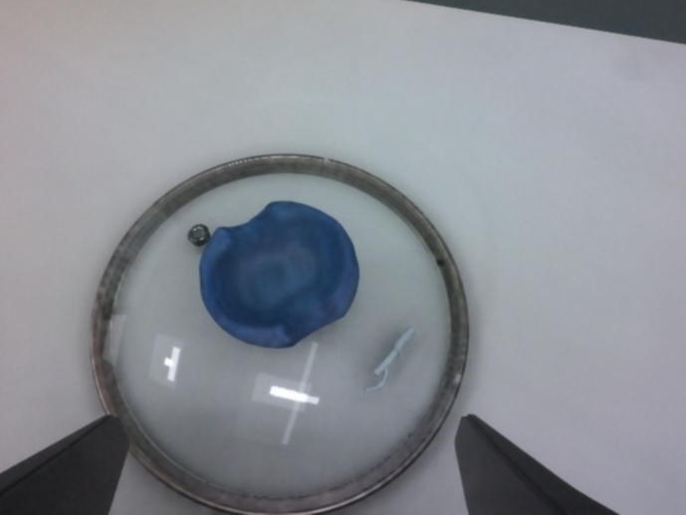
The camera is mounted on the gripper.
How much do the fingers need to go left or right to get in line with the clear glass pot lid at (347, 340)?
17 millimetres to the right
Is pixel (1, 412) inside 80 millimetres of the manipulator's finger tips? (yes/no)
no
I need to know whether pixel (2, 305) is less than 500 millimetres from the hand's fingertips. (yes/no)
yes
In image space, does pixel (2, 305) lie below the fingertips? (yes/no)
no
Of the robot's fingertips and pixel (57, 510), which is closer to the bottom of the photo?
pixel (57, 510)
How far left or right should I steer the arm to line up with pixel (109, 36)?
129 millimetres to the left
